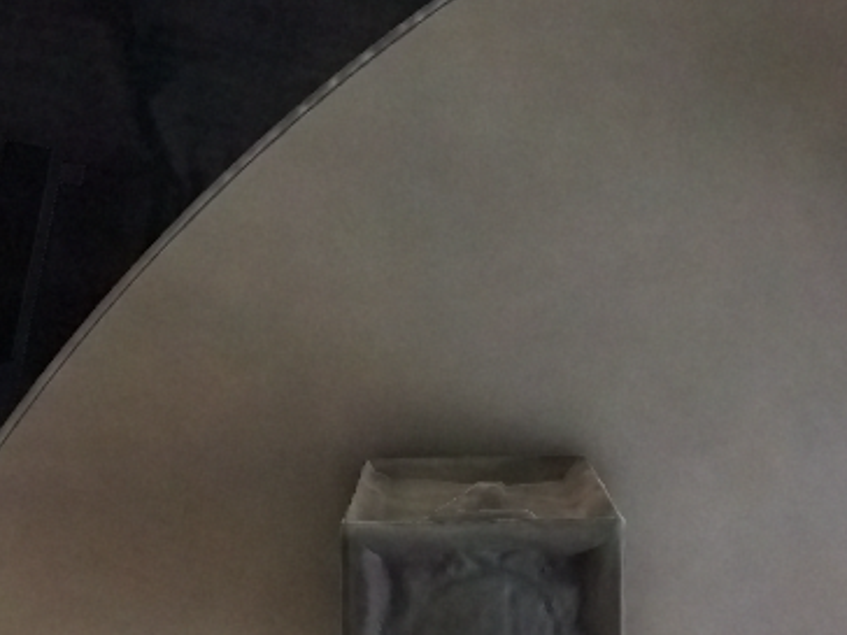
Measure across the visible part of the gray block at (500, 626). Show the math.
Real size ≈ 5.4 cm
Endpoints: (342, 626), (625, 626)
Apparent size = 625 - 342 = 283 px
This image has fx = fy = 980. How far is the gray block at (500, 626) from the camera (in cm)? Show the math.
Depth = focal length · real size / apparent size = 980 · 5.4 / 283 = 18.7 cm
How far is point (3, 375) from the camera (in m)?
1.15
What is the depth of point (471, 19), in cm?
23.9
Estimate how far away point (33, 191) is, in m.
1.17
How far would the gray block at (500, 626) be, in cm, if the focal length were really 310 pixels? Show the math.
Depth = focal length · real size / apparent size = 310 · 5.4 / 283 = 5.9 cm
